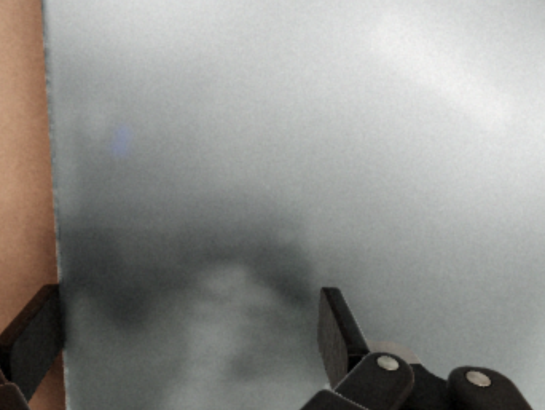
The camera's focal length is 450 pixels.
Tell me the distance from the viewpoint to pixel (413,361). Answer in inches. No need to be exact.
5
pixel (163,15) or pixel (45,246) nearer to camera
pixel (163,15)
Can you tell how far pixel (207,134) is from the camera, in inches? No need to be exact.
5
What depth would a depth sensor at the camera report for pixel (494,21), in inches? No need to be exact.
6
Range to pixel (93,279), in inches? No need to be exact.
6
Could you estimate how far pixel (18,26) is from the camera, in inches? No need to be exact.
5
